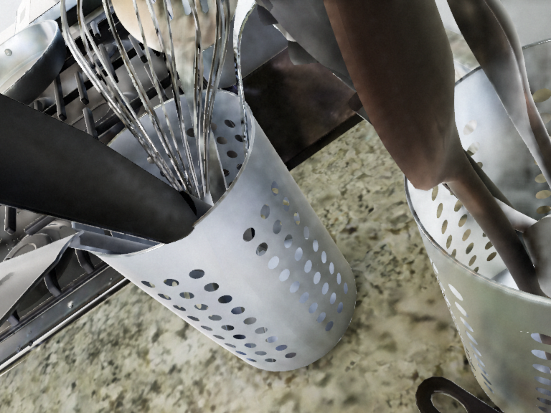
Between pixel column 235, row 317 and the slotted turner at column 16, row 281, the one that comes first in depth is the slotted turner at column 16, row 281.
The direct distance between the silver pan at column 2, row 68 and the silver utensil holder at column 291, row 280 works out to nine hundred fifty-nine millimetres.
Along the optical axis, the whisk at column 205, row 194 is offset behind the serving spoon at column 483, row 26 by one hundred nine millimetres.
The camera is separated from the silver pan at column 2, row 68 by nine hundred sixty-seven millimetres.
With the silver utensil holder at column 291, row 280 set to zero depth, the stove grate at column 83, row 97 sits at four hundred seventy millimetres.
Of pixel column 397, row 341 and pixel column 289, row 182, the shallower in depth is pixel column 289, row 182.
The depth of the black spatula at column 62, row 158 is one hundred seventy-one millimetres.
